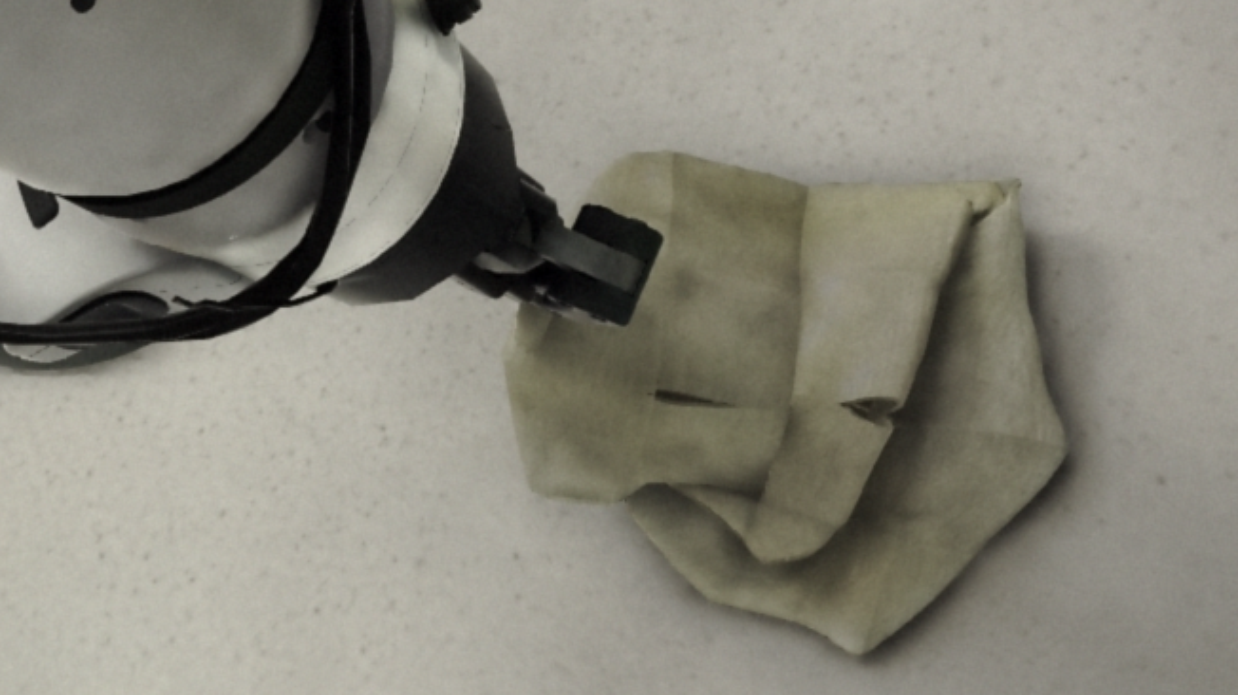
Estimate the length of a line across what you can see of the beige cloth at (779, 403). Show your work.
True size ≈ 17.7 cm
Endpoints: (507, 382), (1062, 426)
Size in pixels = √((1062 - 507)² + (426 - 382)²) = 557 px
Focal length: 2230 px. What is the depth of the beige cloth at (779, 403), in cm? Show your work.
Distance from the camera = focal length · true size / size in pixels = 2230 · 17.7 / 557 = 70.9 cm
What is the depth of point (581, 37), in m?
0.814
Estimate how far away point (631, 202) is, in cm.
72.6
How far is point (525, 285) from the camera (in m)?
0.646
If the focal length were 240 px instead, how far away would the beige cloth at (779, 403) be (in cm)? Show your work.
Distance from the camera = focal length · true size / size in pixels = 240 · 17.7 / 557 = 7.6 cm
